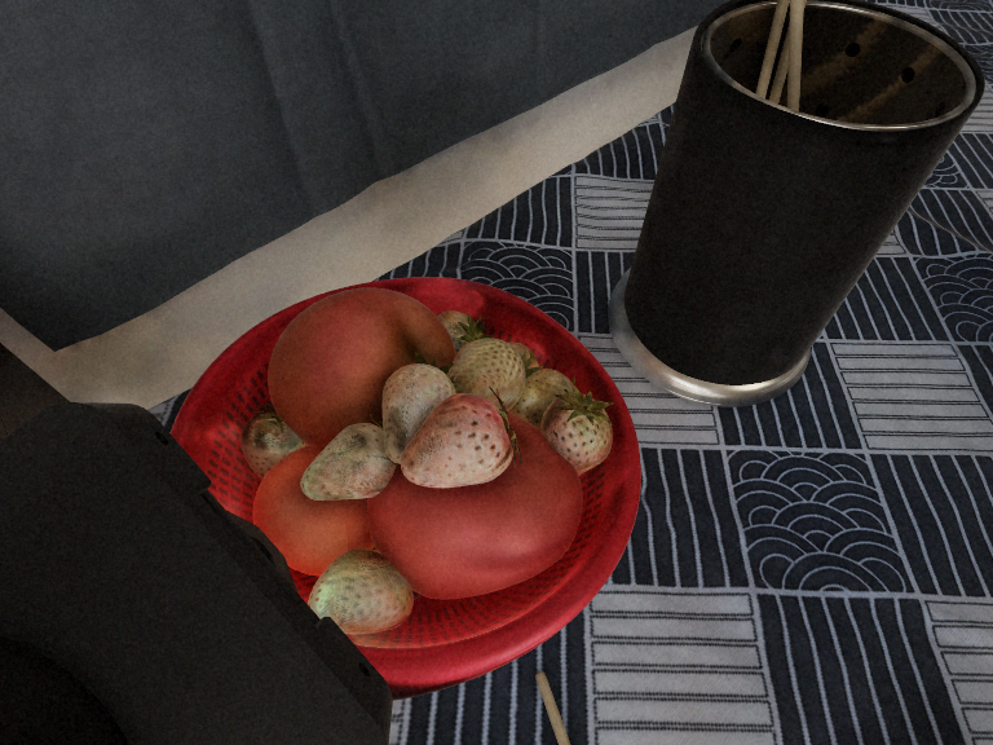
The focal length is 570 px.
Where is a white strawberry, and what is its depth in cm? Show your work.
Location: (367, 607)
Opposite edges: (329, 564), (393, 628)
Apparent size = √((393 − 329)² + (628 − 564)²) = 91 px
True size ≈ 3.1 cm
Depth = focal length × true size ÷ apparent size = 570 × 3.1 ÷ 91 = 19.4 cm
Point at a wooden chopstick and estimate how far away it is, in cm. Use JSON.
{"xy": [798, 9], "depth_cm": 21.3}
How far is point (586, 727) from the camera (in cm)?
23.2
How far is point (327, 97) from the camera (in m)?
0.36
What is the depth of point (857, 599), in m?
0.26
